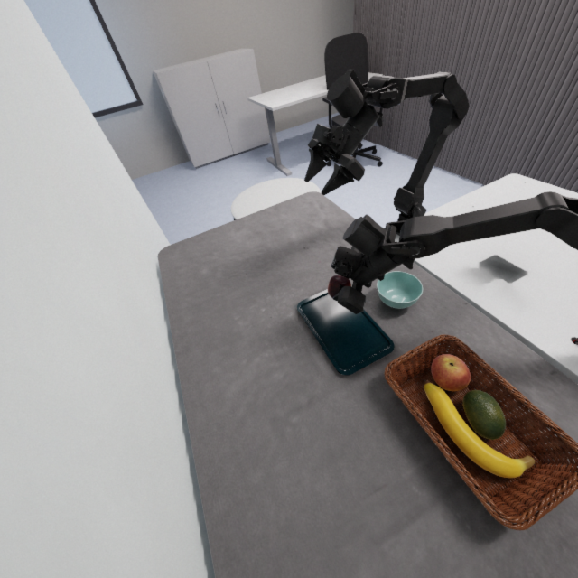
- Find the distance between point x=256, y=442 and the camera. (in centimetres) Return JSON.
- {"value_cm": 57}
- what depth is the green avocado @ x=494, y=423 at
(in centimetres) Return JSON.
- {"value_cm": 47}
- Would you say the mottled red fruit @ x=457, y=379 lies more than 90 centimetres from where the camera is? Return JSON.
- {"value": false}
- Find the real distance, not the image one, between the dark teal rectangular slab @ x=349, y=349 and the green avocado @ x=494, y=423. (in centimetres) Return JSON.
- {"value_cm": 31}
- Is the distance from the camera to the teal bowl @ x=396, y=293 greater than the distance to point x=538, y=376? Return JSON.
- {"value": true}
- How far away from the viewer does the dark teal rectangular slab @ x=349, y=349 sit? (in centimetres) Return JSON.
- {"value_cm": 68}
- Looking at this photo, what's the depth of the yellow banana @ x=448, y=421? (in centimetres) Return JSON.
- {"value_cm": 50}
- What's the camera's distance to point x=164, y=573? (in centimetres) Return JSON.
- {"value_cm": 37}
